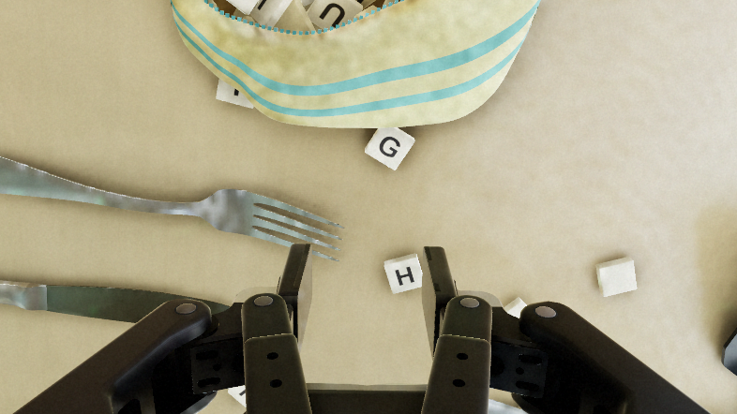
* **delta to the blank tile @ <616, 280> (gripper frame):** 136 millimeters right / 54 millimeters down / 96 millimeters forward.
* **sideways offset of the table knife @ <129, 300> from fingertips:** 136 millimeters left.
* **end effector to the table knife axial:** 98 millimeters.
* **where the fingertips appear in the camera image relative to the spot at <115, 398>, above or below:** Above.
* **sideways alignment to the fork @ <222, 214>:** 78 millimeters left.
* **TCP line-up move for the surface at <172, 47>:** 96 millimeters left / 70 millimeters up.
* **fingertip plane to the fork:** 96 millimeters.
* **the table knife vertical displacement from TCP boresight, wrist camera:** 68 millimeters down.
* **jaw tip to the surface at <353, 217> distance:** 103 millimeters.
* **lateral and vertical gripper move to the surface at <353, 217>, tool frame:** 9 millimeters left / 19 millimeters down.
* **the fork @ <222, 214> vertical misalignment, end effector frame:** 16 millimeters down.
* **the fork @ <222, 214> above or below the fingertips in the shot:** Above.
